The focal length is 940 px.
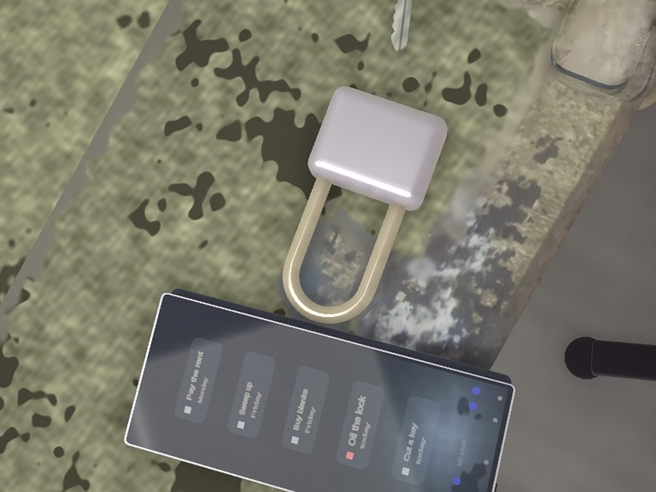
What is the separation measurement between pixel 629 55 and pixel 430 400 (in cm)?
19.2

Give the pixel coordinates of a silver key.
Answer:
(403, 17)

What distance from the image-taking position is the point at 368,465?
42.4 cm

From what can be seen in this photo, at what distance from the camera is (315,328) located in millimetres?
448

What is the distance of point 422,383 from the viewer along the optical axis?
0.427 m

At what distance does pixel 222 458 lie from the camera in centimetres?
43.1

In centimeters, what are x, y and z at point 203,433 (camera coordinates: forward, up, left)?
(43.3, -8.7, 5.7)

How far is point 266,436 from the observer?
430 mm

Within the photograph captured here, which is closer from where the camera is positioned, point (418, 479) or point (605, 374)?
point (418, 479)

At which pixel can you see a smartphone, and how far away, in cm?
[263,400], 43.3 cm

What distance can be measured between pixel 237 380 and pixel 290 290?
0.049 meters

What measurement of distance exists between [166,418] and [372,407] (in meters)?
0.096

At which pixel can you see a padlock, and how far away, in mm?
(398, 164), 442 mm

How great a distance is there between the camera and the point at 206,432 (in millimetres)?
433

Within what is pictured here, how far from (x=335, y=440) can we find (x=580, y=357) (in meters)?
0.928

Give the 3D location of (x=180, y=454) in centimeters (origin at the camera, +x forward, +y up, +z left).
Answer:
(43.3, -9.6, 6.8)

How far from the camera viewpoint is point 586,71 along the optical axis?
455 mm

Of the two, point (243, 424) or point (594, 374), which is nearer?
point (243, 424)

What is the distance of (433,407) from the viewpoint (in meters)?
0.425
